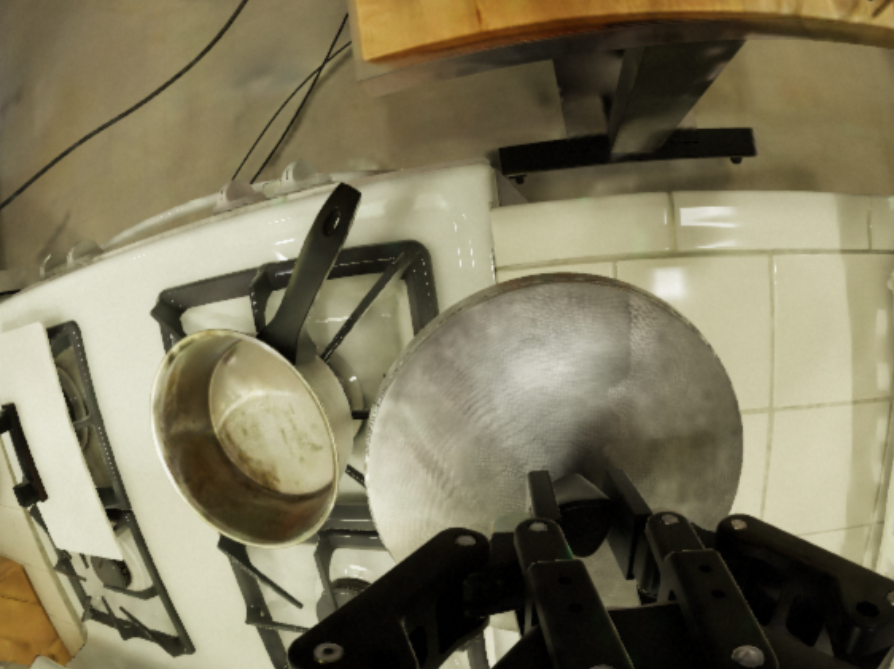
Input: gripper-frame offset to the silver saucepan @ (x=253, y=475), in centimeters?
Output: 22cm to the left, 9cm down, 20cm forward
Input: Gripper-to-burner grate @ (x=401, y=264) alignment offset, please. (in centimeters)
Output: 9cm to the left, 8cm up
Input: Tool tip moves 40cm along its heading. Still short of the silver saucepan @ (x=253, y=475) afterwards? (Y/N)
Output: N
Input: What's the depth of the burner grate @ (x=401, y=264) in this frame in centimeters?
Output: about 32cm
